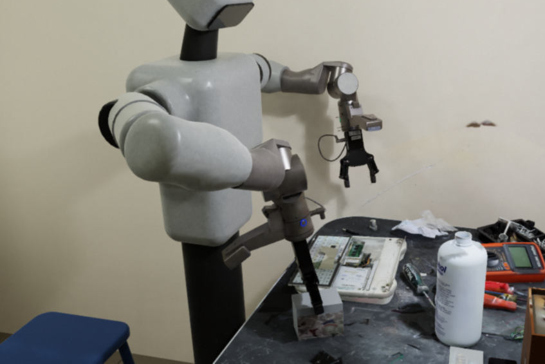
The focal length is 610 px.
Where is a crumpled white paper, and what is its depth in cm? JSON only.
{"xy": [423, 228], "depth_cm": 157.0}
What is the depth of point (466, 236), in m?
1.124
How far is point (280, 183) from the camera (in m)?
1.014
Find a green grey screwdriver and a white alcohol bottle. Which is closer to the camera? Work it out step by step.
Green grey screwdriver: at (421, 287), depth ~ 131.0 cm
White alcohol bottle: at (459, 283), depth ~ 109.8 cm
Depths: 109.8 < 131.0
Answer: white alcohol bottle
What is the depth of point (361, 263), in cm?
143.5
